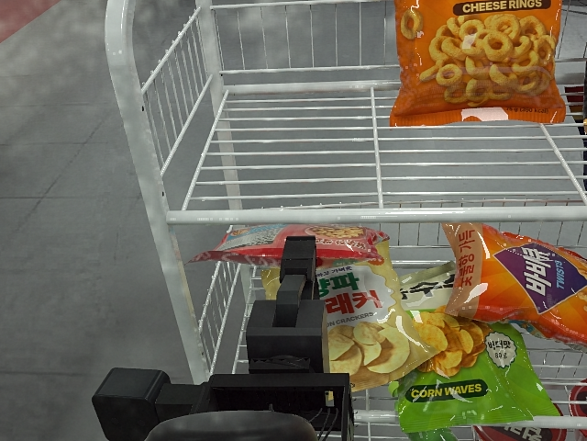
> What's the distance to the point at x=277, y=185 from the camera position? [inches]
83.0
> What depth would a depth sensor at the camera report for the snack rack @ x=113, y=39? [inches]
14.9
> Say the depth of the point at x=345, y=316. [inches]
25.0
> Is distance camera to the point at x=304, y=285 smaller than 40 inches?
Yes.
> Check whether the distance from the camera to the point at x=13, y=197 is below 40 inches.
No.
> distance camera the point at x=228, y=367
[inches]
57.1
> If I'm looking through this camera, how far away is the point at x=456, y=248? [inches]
26.6
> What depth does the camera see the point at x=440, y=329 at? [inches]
24.3
